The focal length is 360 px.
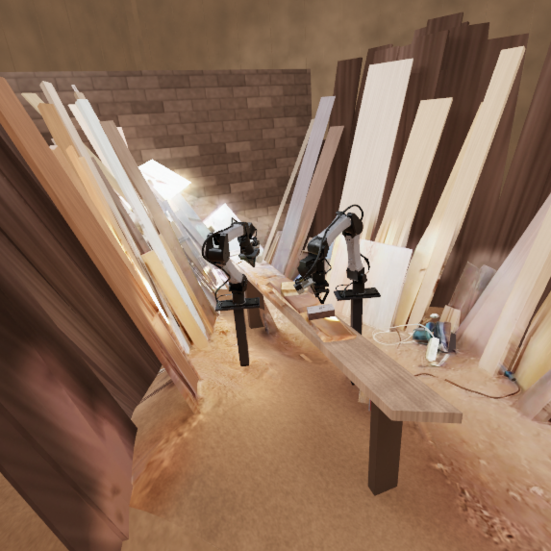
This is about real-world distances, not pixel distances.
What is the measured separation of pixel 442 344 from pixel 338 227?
4.084 ft

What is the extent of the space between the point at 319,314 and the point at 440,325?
3.806 ft

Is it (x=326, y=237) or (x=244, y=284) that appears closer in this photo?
(x=326, y=237)

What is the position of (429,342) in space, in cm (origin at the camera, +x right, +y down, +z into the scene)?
(97.1, 42.5, 226.5)

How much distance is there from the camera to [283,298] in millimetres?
1864

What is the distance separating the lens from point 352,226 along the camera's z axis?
1643 mm

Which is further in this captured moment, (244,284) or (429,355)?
(429,355)

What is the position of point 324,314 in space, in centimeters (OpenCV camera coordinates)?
(22.3, 17.9, 163.5)

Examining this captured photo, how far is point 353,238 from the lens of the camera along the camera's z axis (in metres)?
1.675

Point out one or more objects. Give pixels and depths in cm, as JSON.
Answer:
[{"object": "orange brown plank", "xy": [342, 333], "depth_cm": 151.8}]

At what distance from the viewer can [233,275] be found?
1714mm

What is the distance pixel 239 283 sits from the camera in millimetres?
1766

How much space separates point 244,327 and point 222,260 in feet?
1.539

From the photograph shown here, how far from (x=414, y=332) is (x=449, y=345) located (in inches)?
9.01

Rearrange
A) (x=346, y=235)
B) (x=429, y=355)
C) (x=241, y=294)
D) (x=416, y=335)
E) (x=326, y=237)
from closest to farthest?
(x=326, y=237)
(x=346, y=235)
(x=241, y=294)
(x=429, y=355)
(x=416, y=335)

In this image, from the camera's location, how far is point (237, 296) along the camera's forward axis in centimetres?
180.2

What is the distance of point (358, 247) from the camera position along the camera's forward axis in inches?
67.83

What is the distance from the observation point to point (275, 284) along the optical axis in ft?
6.450
